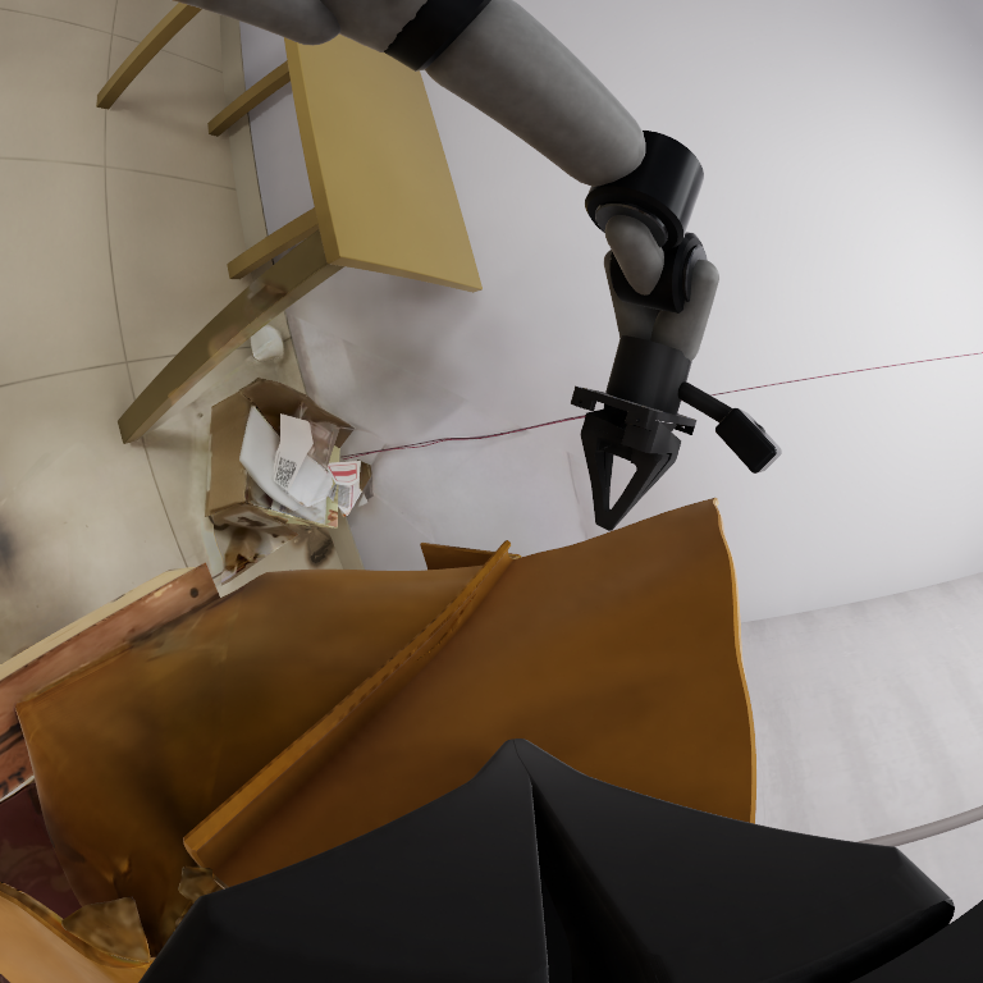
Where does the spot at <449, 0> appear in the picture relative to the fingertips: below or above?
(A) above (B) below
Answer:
(A)
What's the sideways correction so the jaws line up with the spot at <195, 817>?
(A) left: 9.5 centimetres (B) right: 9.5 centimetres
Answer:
(A)
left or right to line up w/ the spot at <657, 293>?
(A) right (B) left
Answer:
(A)
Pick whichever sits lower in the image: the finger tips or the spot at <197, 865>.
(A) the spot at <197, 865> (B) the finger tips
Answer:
(A)
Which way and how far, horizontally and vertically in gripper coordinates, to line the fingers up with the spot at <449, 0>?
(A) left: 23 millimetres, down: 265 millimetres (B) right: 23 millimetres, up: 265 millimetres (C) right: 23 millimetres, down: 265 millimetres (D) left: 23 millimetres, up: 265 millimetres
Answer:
(D)
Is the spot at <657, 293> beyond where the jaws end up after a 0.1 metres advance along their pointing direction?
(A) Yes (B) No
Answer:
(A)
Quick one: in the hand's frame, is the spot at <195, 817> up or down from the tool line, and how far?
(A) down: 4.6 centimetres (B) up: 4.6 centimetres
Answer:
(A)
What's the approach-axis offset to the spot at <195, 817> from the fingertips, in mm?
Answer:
20 millimetres
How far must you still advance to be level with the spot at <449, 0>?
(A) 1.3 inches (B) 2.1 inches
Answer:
(B)
